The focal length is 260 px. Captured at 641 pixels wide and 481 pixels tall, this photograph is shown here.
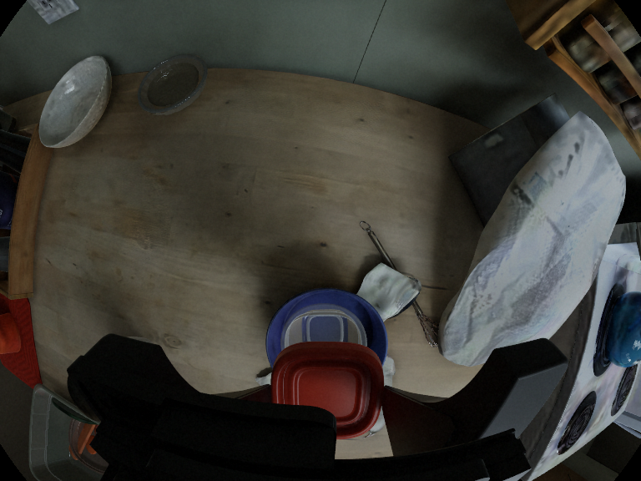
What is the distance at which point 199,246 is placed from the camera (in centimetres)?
26.1

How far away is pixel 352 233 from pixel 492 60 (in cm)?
25.9

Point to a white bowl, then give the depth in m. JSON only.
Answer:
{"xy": [59, 129], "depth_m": 0.228}

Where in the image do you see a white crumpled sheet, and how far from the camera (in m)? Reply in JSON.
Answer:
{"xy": [540, 245], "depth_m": 0.184}

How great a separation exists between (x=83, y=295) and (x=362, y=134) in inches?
16.34

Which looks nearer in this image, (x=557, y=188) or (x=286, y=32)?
(x=557, y=188)

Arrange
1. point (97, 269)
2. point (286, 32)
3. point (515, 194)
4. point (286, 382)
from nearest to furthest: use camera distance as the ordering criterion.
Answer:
point (286, 382), point (515, 194), point (286, 32), point (97, 269)

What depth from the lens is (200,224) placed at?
10.35 inches

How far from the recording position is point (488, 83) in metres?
0.236

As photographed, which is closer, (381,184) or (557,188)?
(557,188)

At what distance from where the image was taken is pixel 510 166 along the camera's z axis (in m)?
0.208

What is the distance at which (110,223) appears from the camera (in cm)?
25.1

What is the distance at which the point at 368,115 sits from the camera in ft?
0.947

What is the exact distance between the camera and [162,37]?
21.0 cm

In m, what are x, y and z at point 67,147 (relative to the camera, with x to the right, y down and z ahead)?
(-0.387, -0.142, 0.247)

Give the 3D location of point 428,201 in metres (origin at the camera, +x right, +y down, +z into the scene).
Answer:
(0.128, -0.046, 0.289)

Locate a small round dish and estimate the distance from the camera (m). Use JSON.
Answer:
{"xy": [165, 80], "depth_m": 0.259}

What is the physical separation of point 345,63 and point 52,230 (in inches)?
18.48

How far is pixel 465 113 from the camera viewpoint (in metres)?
0.314

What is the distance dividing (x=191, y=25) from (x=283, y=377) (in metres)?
0.353
